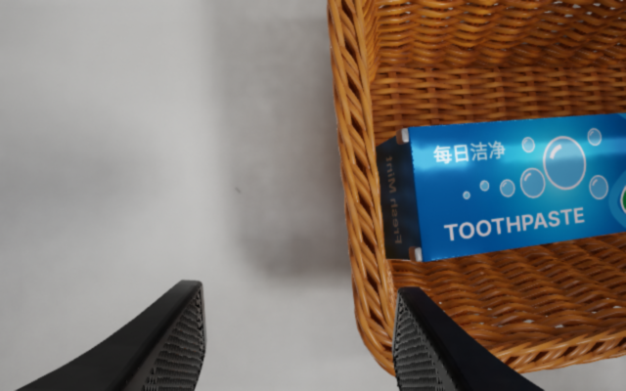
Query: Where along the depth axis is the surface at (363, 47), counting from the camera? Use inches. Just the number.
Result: 7
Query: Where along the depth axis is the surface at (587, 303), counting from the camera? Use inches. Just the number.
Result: 9
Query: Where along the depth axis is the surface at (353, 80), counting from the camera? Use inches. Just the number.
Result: 7
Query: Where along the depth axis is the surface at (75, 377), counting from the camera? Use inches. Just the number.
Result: 3
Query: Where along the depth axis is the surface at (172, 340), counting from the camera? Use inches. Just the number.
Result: 4
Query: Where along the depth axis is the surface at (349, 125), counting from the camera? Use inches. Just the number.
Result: 7
